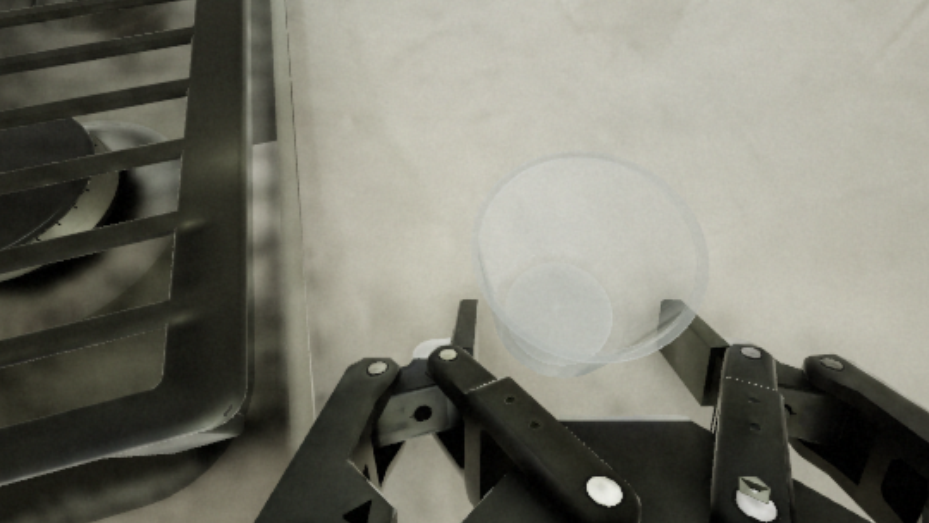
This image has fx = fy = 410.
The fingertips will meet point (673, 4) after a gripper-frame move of 9.0 centimeters to the right, 14.5 centimeters up and 15.5 centimeters forward.
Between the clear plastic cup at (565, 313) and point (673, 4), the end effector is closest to the clear plastic cup.
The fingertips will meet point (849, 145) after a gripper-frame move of 15.9 centimeters to the right, 6.1 centimeters up and 7.0 centimeters forward.
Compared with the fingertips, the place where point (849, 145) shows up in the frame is higher.
